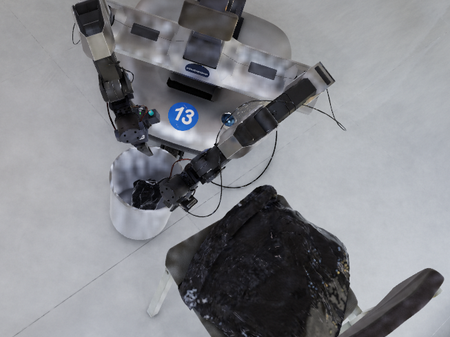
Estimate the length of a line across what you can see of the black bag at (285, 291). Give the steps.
True size: about 39.2 cm
Opposite edges: (210, 231), (338, 333)
Apparent size = sqrt((338 - 210)^2 + (333 - 231)^2) = 164 px
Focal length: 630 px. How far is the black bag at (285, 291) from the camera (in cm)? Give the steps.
Depth = focal length * true size / apparent size = 630 * 39.2 / 164 = 150.6 cm
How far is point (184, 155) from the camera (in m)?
2.230
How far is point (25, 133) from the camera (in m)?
2.167
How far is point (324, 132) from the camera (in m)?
2.392
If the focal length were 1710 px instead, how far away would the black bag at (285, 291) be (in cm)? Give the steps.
Depth = focal length * true size / apparent size = 1710 * 39.2 / 164 = 408.7 cm
